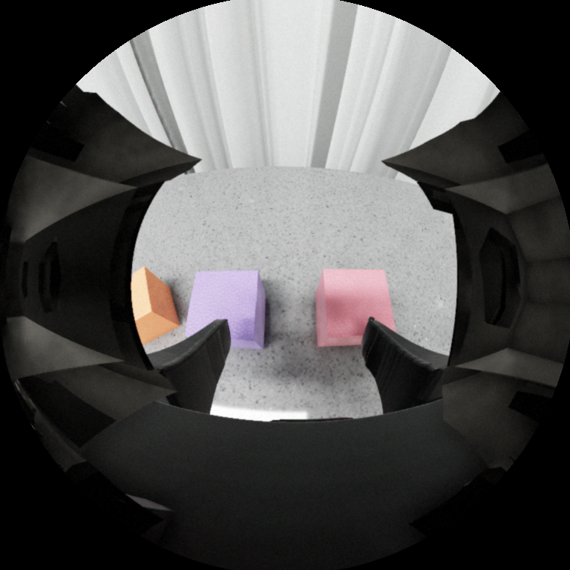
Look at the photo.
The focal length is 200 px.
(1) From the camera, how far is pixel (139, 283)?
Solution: About 17.4 cm
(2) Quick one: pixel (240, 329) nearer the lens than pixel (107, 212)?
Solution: No
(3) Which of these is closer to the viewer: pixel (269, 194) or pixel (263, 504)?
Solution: Pixel (263, 504)
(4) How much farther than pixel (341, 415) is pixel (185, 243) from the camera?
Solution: About 9.5 cm
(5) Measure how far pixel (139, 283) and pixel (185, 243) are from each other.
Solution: About 11.0 cm
